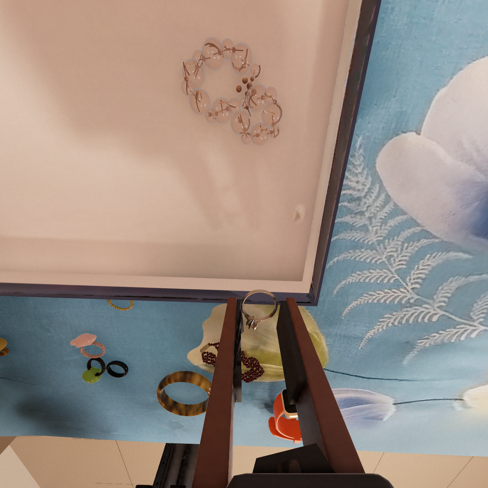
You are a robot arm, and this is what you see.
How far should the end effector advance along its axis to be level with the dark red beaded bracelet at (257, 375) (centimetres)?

It's 1.8 centimetres.

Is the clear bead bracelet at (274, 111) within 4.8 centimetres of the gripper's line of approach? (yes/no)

no

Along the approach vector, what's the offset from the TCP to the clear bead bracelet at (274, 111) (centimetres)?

I'd say 5.6 centimetres.

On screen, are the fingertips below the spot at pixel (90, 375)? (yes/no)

No.

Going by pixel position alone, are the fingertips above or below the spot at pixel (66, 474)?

In the photo, the fingertips are above the spot at pixel (66, 474).

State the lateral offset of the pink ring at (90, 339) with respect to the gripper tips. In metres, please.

0.153 metres left, more or less.

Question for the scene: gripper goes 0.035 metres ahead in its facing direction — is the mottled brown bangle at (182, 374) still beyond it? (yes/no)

no

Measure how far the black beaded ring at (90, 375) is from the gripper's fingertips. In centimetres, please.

20.6 centimetres away.

